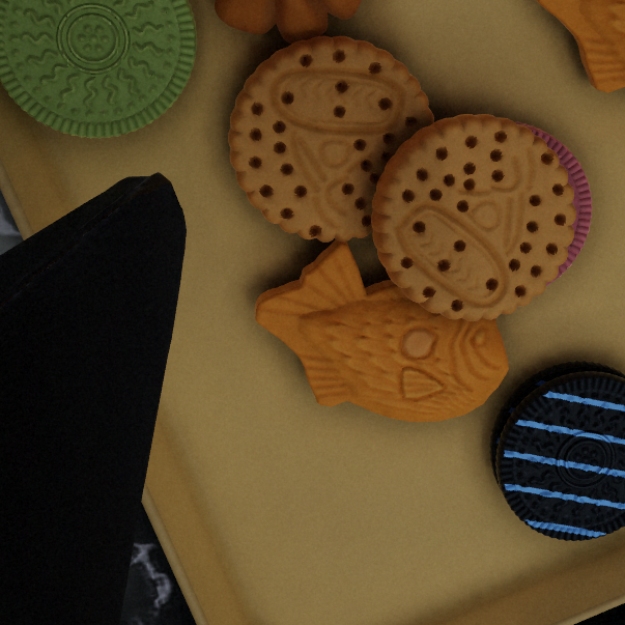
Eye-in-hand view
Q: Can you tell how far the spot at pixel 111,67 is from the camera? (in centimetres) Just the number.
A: 26.9
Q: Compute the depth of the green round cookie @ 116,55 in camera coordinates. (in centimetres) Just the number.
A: 26.9
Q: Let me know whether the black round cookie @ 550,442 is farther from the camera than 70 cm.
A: No.
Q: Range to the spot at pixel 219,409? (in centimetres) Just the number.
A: 30.7
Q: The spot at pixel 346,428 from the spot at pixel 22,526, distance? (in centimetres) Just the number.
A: 20.2
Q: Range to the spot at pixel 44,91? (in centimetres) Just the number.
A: 27.1
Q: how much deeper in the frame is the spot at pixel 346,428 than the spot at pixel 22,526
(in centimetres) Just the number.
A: 19.9
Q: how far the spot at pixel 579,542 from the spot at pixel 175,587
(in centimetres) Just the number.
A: 11.0
